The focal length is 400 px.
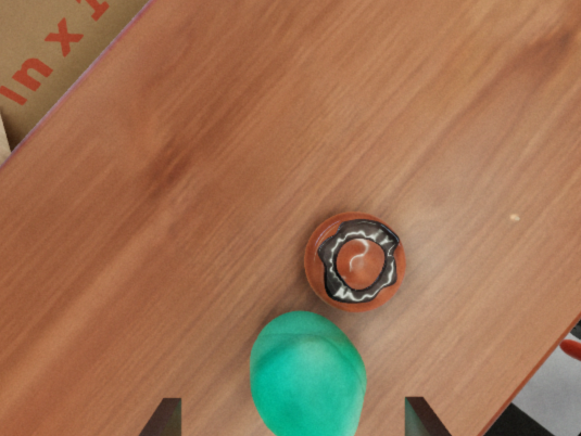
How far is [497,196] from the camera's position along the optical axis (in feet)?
0.863

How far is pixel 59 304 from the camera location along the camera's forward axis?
0.254 meters

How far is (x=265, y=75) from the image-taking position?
0.258 m

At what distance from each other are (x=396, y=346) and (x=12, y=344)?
242mm

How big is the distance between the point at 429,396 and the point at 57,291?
245 mm

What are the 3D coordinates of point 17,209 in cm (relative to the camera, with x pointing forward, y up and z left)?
(25.3, 0.5, 17.2)

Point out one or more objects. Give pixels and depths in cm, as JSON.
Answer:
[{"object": "brown round toy donut", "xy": [336, 266], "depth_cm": 23.3}, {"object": "green ball", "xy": [302, 386], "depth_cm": 19.7}]

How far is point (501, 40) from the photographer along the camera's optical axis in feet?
0.862

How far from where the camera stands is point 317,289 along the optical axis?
0.776 ft

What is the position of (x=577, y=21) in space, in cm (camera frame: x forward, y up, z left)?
(26.5, 12.9, -18.8)

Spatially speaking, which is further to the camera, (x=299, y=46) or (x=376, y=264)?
(x=299, y=46)

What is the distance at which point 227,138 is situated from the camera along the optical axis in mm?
257

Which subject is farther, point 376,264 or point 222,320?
point 222,320

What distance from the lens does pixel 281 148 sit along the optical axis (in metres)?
0.258

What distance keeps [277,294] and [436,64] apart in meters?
0.180

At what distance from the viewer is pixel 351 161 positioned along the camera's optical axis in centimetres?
26.0

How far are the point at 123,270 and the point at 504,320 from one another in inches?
9.65
